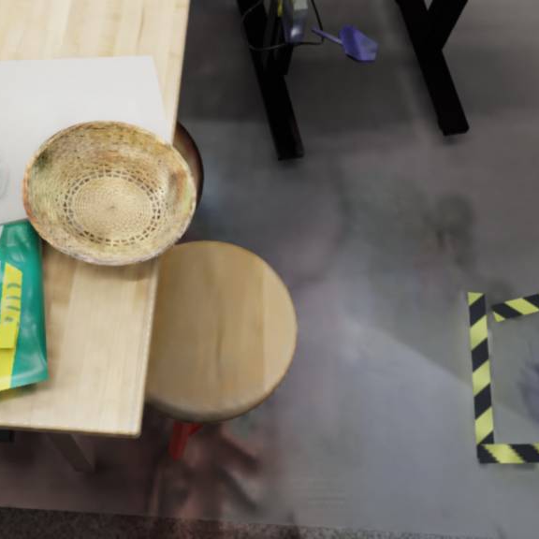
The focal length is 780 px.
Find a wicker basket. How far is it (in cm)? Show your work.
Position in the image: (37, 205)
Edge pixels: (24, 171), (193, 214)
Apparent span = √((193 - 24)² + (214 - 171)²) = 174 px
Physical span ≈ 22.6 cm
Distance = focal length × physical span / apparent span = 780 × 22.6 / 174 = 101.3 cm
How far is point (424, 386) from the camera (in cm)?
205.2
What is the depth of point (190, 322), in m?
1.36
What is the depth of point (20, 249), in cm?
99.9
